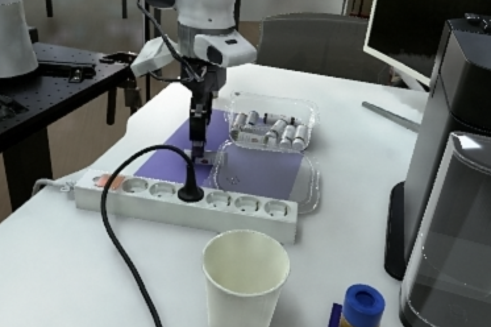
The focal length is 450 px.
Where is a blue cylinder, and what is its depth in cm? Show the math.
Location: (369, 309)
Opposite edges: (343, 302), (382, 312)
Size in the image = √((382 - 343)² + (312 - 302)²) = 40 px
Real size ≈ 3.8 cm
Distance from the camera = focal length · real size / size in the image = 450 · 3.8 / 40 = 42.8 cm
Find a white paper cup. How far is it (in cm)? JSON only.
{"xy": [254, 273], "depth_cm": 48.7}
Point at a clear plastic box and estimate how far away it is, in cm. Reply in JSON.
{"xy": [257, 149], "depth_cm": 77.2}
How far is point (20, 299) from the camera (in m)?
0.504
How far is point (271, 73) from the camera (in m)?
1.254
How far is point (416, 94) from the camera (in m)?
1.187
